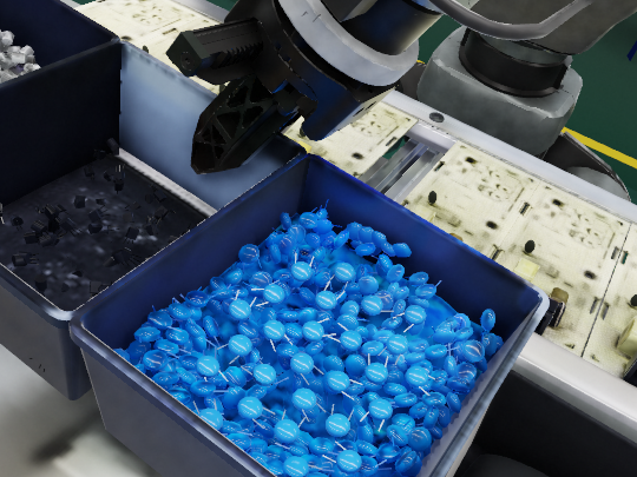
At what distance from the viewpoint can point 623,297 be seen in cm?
41.7

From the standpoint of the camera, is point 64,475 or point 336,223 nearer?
point 336,223

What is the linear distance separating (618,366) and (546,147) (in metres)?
0.290

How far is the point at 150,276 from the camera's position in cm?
24.4

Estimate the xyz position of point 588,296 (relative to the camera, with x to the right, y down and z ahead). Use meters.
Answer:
(0.156, 0.033, 0.412)

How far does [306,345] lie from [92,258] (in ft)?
0.330

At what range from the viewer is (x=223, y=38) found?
25.6 centimetres

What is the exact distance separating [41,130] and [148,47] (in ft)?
0.707

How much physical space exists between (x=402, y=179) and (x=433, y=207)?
56 millimetres

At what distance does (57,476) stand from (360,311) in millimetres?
164

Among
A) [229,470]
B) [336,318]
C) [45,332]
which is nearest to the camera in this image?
[229,470]

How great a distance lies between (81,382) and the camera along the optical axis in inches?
10.32

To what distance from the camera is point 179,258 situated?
0.255m

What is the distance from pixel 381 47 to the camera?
255 mm

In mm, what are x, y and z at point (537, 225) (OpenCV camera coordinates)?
(139, -8, 454)

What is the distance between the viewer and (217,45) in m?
0.252

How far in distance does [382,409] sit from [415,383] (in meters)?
0.017

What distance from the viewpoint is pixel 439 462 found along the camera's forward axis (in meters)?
0.212

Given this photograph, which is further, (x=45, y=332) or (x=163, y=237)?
(x=163, y=237)

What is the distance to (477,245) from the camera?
0.426 metres

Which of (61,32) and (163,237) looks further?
(61,32)

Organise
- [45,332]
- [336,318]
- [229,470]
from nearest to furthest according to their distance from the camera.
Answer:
[229,470] < [45,332] < [336,318]

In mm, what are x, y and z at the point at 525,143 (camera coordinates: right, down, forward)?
(178, -82, 614)
